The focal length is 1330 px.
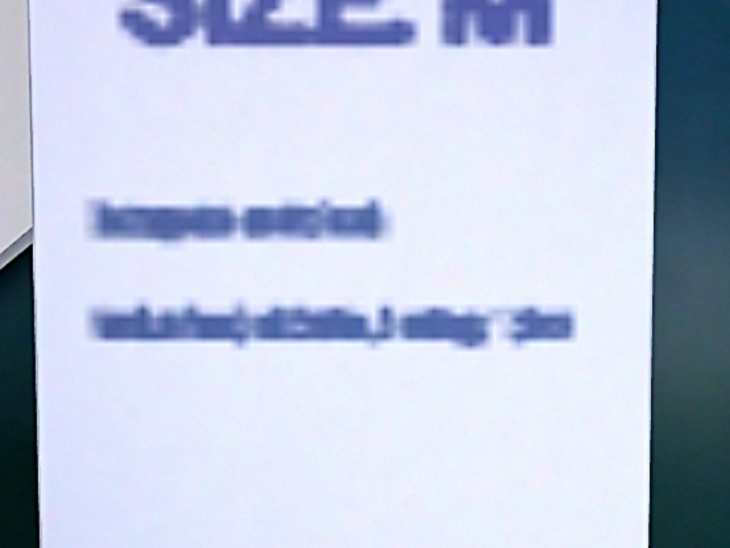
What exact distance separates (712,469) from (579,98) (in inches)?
6.31

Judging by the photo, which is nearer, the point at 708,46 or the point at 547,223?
the point at 547,223

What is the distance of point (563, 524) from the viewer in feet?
0.35

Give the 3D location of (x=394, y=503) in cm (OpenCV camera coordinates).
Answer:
(0.2, 1.9, 10.6)

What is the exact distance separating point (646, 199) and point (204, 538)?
0.04 meters

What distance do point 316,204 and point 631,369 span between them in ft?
0.09

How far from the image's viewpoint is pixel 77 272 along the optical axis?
10.6 centimetres

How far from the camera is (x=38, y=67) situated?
10.6cm

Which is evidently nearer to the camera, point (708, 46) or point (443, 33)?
point (443, 33)

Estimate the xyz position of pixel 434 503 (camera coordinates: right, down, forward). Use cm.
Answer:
(0.6, 1.9, 10.6)

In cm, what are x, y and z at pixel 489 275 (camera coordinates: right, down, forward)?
(1.0, 0.0, 10.5)

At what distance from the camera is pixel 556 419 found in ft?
0.35

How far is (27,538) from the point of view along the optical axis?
0.25m

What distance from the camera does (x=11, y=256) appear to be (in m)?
0.25

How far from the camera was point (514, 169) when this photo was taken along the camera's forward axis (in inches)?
4.14

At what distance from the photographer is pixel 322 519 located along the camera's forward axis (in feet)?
0.35

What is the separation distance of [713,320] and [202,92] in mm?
164

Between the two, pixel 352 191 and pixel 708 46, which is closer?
pixel 352 191

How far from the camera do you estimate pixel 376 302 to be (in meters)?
0.11

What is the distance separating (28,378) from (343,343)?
159mm
